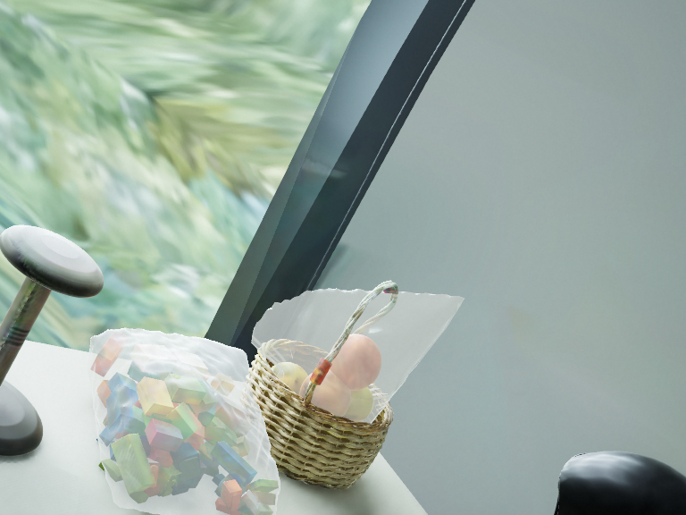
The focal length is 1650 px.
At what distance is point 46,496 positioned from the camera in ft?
5.98

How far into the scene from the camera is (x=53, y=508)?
1.81 meters

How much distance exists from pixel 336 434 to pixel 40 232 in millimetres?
521

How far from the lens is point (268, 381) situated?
215.9 centimetres

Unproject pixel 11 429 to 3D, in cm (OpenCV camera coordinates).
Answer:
(-37.6, 19.5, 186.8)

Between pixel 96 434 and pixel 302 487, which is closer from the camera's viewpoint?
pixel 96 434

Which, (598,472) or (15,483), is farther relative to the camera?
(15,483)

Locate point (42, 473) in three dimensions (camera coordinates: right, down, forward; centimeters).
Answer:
(-33.9, 24.3, 186.1)

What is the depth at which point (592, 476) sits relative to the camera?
1.31 meters

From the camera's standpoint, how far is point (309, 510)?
83.50 inches

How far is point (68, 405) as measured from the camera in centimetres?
202.8

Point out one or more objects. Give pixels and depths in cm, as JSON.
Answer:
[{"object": "stand", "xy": [61, 261], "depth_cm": 180.0}, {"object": "tan wicker basket", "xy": [285, 439], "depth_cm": 215.3}]

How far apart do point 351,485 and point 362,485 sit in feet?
0.10

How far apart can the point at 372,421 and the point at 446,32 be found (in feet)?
4.08

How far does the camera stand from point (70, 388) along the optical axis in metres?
2.07

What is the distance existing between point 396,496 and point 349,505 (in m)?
0.12

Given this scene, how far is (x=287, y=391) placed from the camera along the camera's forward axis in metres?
2.14

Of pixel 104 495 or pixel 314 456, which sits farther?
pixel 314 456
